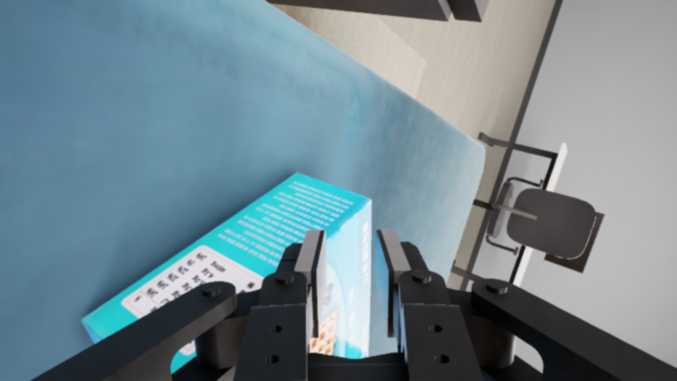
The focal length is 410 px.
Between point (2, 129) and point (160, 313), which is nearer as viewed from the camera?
point (160, 313)

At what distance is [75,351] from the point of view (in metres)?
0.17

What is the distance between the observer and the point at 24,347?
14.8cm

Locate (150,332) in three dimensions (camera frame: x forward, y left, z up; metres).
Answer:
(0.089, 0.041, -0.031)

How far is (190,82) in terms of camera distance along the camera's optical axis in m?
0.17

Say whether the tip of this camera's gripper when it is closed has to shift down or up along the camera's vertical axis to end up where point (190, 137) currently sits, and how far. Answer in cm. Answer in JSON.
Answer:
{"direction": "up", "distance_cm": 5.0}

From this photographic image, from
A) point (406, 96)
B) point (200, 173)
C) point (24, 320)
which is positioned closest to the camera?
point (24, 320)

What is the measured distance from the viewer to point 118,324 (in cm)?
16.1

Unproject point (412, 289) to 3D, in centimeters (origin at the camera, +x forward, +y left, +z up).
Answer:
(10.4, -1.9, -2.5)

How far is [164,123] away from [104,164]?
0.03 metres

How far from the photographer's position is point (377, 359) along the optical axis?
8.2 centimetres

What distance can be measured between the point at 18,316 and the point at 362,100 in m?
0.23

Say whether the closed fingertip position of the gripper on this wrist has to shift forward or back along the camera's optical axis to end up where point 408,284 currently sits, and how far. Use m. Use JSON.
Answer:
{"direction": "back", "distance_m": 0.042}

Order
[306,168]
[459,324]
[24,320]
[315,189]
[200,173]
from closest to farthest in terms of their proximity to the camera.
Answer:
[459,324] < [24,320] < [200,173] < [315,189] < [306,168]

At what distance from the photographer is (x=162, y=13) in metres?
0.15

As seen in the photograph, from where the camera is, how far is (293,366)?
70mm

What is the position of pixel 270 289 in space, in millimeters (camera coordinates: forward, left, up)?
(106, 18, -26)

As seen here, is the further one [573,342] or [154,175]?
[154,175]

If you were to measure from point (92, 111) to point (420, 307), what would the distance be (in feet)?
0.42

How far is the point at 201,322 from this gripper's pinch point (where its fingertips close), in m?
0.07

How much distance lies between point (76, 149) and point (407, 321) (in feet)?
0.42

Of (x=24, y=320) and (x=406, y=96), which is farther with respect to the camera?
(x=406, y=96)

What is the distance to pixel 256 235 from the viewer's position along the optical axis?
204 mm

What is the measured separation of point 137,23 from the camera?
14.7 cm

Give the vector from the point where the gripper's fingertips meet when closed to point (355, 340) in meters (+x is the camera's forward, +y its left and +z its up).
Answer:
(0.127, -0.007, -0.076)

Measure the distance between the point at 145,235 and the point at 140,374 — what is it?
0.350ft

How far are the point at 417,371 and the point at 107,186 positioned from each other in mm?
138
